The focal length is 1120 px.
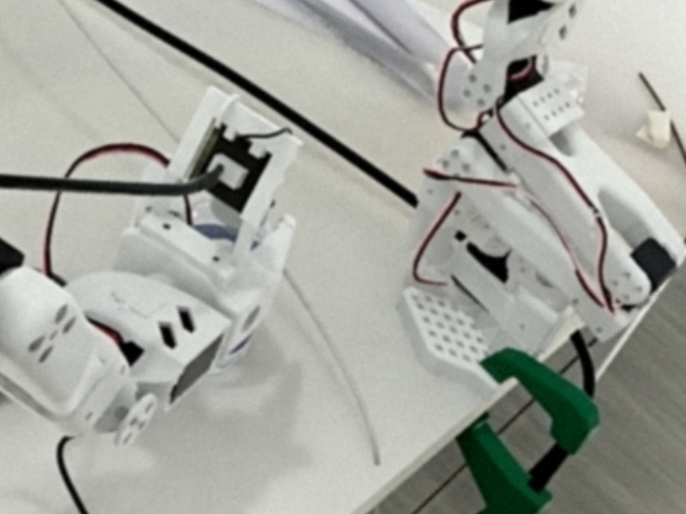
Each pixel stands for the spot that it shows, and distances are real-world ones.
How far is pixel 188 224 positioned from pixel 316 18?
46.9 centimetres

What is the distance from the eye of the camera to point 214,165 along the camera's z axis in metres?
0.47

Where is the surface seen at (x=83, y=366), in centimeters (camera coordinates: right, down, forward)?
(-7.9, 3.3, 34.6)

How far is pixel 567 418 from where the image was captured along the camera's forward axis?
2.097 feet

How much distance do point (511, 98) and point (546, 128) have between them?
28 millimetres

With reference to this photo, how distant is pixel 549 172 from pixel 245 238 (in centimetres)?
20.6

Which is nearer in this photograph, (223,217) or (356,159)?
(223,217)

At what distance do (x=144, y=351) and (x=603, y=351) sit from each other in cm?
120.9

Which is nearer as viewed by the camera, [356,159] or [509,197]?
[509,197]

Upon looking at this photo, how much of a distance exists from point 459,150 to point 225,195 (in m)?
0.19

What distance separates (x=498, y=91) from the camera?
60.8 centimetres

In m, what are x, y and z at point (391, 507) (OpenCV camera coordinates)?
(0.065, 0.336, 1.507)

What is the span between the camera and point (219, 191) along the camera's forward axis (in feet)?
1.58

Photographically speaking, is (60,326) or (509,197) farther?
(509,197)

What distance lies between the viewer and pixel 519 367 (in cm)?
65.4

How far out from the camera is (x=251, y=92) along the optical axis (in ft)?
2.60

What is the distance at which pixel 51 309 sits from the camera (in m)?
0.30

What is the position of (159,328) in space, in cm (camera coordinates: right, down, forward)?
(-7.5, 2.9, 46.4)

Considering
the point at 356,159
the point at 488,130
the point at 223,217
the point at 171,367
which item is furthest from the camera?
the point at 356,159

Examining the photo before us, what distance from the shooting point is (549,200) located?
61.4cm

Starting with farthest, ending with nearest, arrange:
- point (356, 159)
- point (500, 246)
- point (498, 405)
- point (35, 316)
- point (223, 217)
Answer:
point (498, 405), point (356, 159), point (500, 246), point (223, 217), point (35, 316)

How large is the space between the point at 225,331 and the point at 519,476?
286 millimetres

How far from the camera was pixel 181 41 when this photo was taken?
807 millimetres
